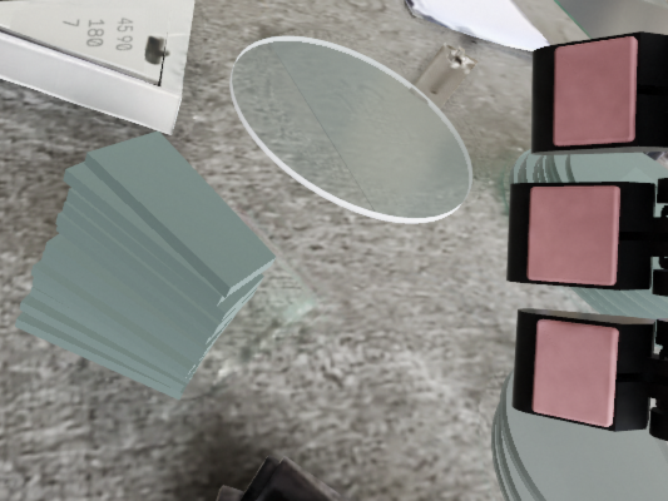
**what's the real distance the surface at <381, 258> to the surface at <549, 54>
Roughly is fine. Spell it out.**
eight inches

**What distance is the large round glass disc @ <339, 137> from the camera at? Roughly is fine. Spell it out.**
fifteen inches

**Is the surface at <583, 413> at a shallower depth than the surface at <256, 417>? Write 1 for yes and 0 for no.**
1

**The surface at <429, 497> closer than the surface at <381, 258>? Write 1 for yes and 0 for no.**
1

